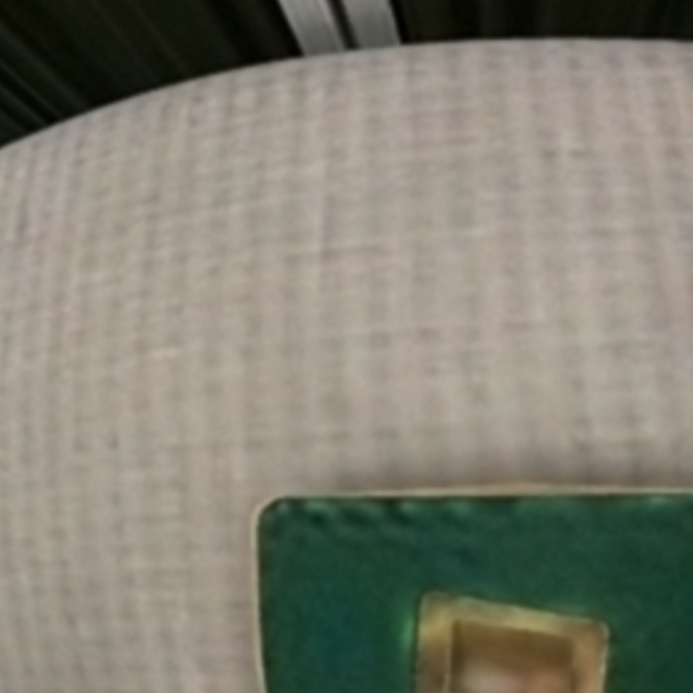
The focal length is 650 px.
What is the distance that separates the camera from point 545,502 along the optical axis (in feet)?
0.365

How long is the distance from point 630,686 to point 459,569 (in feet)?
0.129

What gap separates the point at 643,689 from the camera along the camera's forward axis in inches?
3.83

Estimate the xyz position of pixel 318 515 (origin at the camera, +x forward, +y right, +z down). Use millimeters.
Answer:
(122, -6, 32)

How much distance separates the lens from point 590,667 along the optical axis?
103mm

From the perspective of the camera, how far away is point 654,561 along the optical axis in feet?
0.338

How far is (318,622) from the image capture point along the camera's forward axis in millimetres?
117

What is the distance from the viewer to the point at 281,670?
0.117m

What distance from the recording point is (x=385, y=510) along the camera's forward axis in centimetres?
11.9

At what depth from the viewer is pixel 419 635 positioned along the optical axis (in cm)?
11.3

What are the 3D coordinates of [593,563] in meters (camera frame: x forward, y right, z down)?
(0.106, 0.044, 0.039)

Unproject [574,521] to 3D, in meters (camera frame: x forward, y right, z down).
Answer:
(0.109, 0.041, 0.032)

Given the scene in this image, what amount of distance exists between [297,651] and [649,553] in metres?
0.070

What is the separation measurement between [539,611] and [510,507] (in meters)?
0.020

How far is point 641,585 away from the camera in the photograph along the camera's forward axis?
0.103m
